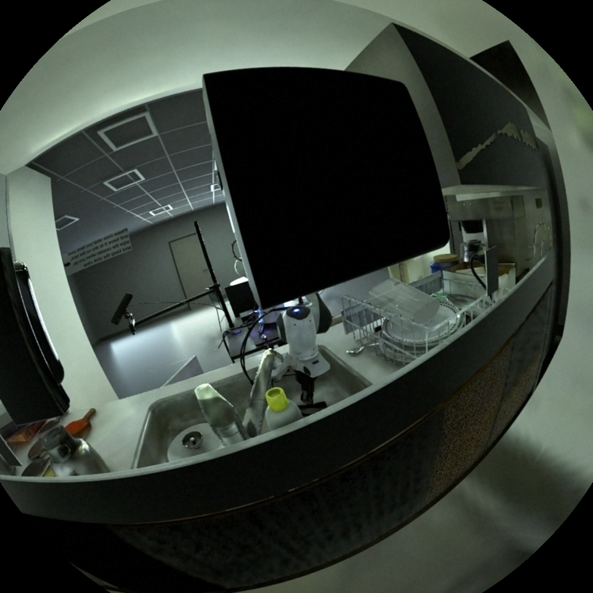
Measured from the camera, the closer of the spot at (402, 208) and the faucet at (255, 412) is the spot at (402, 208).
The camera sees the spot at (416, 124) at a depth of 32.8 cm.
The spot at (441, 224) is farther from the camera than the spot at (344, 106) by 9.3 cm.
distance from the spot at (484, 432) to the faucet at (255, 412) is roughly 100.1 cm
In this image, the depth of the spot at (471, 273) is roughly 90.9 cm.
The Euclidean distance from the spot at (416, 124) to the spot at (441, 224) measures 19.6 cm.
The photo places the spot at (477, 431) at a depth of 64.0 cm.
